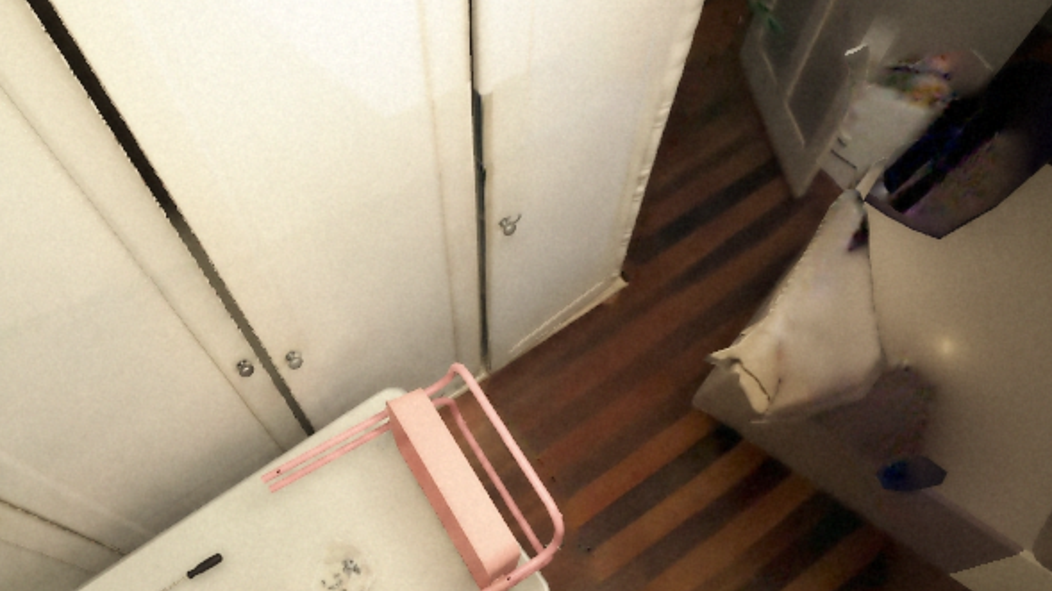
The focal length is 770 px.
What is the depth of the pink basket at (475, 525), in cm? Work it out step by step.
True size ≈ 41.6 cm
Edges: (399, 396), (509, 585)
Size in pixels = √((509 - 399)² + (585 - 396)²) = 219 px
Distance from the camera = focal length · true size / size in pixels = 770 · 41.6 / 219 = 146.3 cm
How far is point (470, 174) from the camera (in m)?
1.539
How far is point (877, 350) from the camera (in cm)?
204.9
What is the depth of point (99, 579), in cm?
167.0
